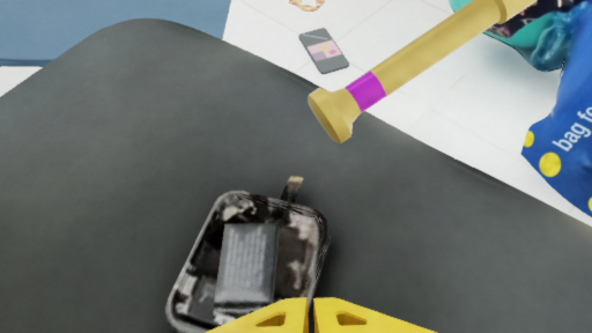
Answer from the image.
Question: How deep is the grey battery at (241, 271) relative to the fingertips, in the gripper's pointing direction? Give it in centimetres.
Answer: 2 centimetres

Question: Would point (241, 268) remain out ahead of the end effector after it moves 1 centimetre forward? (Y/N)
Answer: Y

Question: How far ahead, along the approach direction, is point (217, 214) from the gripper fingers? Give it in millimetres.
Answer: 48 millimetres

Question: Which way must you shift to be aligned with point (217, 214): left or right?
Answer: Left

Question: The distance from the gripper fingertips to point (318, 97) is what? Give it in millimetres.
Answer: 48 millimetres

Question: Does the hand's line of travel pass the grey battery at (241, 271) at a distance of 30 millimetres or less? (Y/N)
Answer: Y

